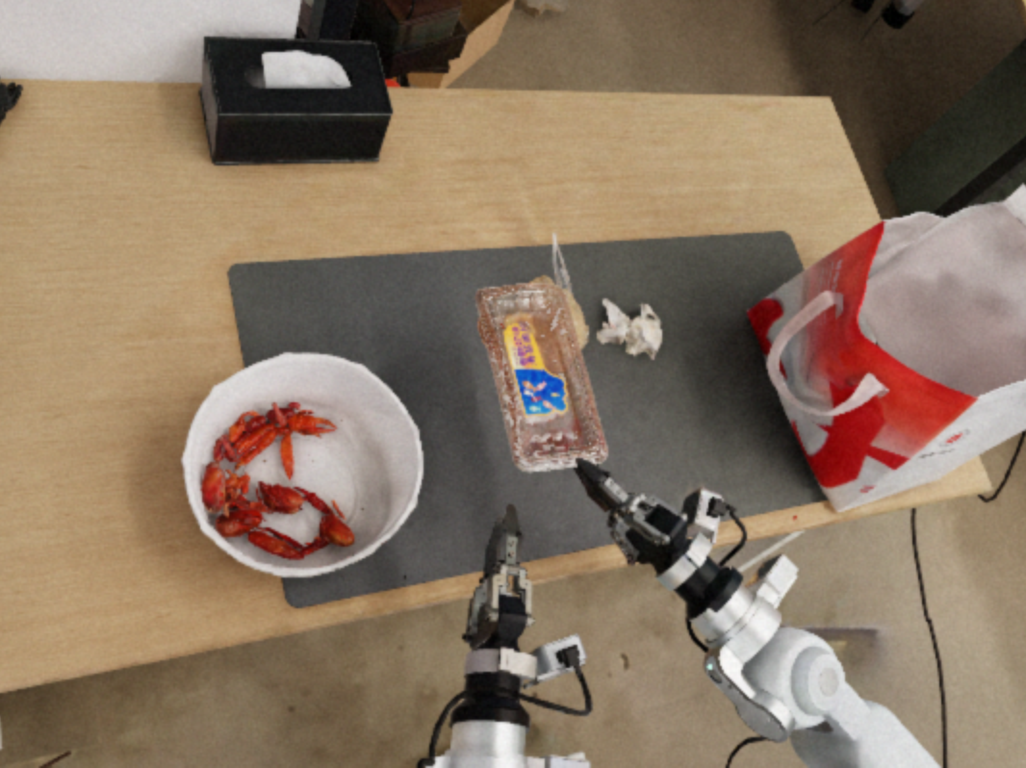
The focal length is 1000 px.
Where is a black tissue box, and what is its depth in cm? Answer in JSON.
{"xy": [293, 116], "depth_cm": 114.2}
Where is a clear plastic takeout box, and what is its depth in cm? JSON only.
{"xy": [559, 416], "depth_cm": 100.9}
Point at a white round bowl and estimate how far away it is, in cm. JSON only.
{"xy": [389, 457], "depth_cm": 107.9}
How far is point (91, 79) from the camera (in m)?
1.185
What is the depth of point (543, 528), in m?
1.143
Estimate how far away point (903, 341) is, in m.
1.406
